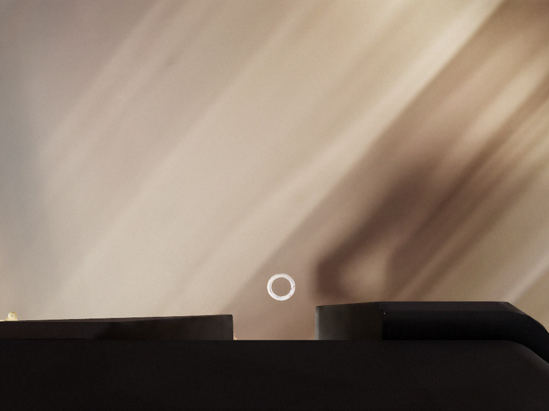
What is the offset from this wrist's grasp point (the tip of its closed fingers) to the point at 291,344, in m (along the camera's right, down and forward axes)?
(0.002, -0.025, -0.078)

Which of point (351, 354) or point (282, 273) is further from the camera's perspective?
point (282, 273)

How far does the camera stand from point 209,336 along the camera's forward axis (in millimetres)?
90

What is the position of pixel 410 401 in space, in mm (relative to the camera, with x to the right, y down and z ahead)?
(12, 18, 33)

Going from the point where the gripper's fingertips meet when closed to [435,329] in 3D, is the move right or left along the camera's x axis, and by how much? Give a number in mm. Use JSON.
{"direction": "right", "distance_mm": 18}

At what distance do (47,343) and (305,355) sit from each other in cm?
2.9

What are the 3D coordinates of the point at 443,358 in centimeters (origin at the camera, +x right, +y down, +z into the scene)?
(1.8, 1.6, 3.9)

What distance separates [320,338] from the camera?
9.8 centimetres

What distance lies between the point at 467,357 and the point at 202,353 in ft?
0.09

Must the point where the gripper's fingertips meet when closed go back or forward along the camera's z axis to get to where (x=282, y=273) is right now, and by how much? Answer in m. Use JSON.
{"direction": "forward", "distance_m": 0.038}

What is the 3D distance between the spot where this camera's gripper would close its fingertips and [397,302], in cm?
8.1

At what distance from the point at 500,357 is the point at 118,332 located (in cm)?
4.5

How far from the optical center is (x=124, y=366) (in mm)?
40

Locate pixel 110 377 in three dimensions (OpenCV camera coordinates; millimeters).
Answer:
(-17, 17, 39)

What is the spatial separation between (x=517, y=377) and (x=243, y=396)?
26 mm

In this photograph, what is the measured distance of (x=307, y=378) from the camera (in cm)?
3.8

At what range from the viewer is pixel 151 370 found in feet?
0.13

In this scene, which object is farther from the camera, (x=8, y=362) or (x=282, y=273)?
(x=282, y=273)

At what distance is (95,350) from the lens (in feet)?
0.14

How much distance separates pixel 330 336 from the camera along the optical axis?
81 millimetres

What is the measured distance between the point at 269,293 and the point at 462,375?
125mm

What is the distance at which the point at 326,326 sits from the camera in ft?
0.29

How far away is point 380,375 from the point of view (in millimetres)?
38
